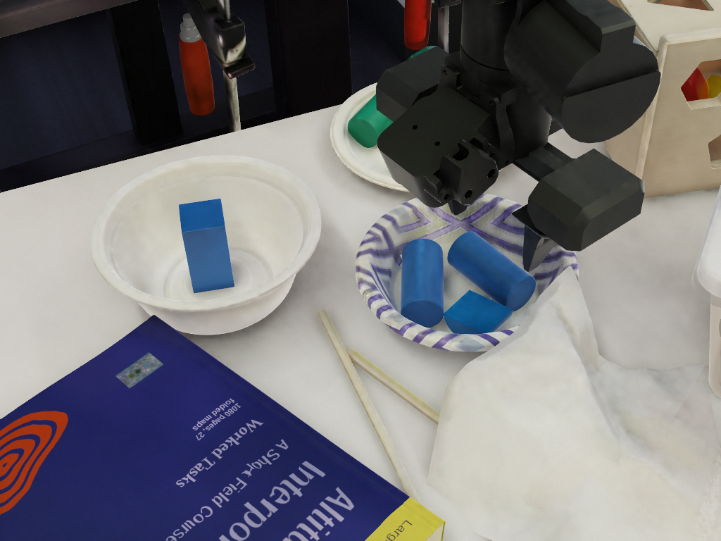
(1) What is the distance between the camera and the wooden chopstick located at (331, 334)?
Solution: 745 mm
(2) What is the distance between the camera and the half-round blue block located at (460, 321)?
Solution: 729 mm
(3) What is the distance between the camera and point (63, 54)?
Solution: 2358 mm
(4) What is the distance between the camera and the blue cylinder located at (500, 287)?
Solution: 741 mm
